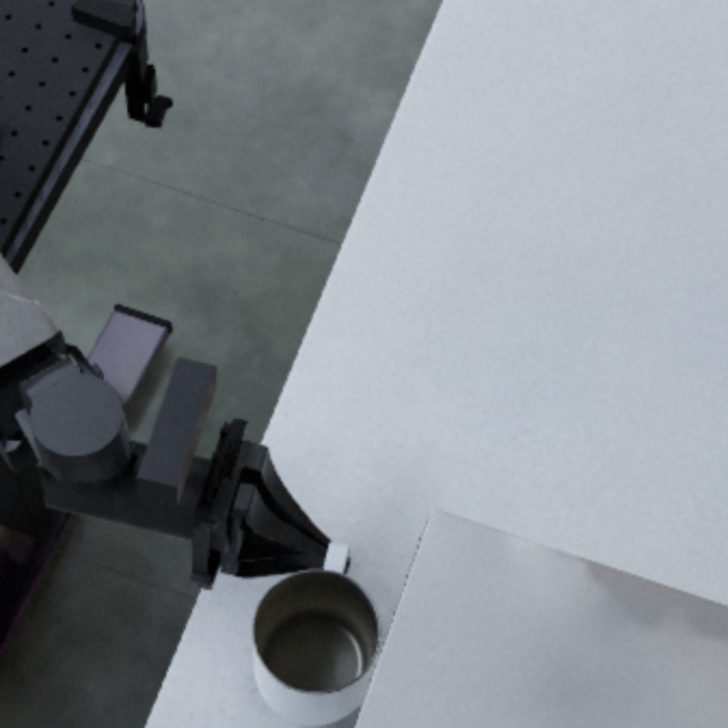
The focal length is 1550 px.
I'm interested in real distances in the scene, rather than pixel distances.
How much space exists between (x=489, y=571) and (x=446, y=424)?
0.471 m

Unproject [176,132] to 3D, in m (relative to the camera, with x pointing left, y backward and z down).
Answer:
(0.285, -2.388, -0.351)

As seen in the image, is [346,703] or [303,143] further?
[303,143]

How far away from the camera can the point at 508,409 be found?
48.88 inches

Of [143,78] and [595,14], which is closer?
[595,14]

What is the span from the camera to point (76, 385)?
0.971m

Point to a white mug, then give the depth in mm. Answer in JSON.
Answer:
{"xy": [316, 668], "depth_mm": 1068}

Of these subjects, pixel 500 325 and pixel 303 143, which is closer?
pixel 500 325

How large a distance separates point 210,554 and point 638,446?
1.230ft

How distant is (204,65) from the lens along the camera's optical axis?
8.039ft

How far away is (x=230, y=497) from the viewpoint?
3.236ft

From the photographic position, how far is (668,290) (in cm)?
130.3

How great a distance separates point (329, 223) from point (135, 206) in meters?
0.288

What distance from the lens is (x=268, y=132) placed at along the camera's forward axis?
2.399m

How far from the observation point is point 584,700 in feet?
2.414

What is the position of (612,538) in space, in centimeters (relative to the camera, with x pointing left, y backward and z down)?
(-19.3, -119.4, 13.6)

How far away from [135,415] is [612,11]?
0.988 meters

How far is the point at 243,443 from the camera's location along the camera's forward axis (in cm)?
100.9
